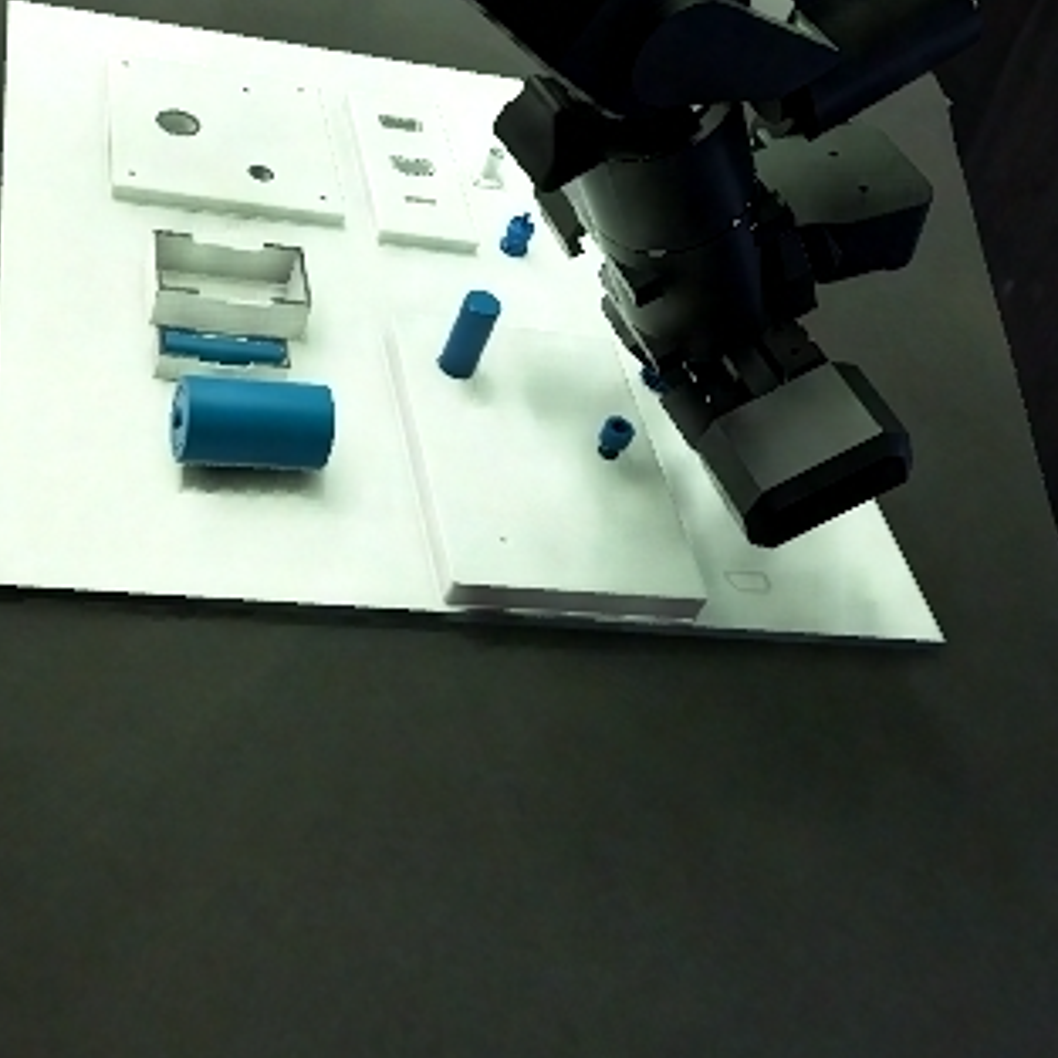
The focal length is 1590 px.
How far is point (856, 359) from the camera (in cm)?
79.5
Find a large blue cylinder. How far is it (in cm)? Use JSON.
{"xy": [221, 414], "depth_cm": 59.5}
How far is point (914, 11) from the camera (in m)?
0.490
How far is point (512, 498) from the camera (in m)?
0.626
